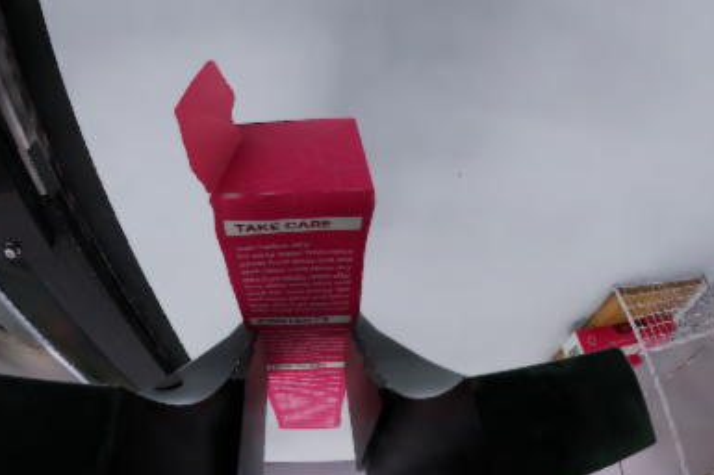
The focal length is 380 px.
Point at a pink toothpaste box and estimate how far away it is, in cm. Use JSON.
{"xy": [293, 197], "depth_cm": 7.5}
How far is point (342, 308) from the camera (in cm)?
10.4
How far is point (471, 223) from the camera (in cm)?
24.1
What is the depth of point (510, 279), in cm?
28.8
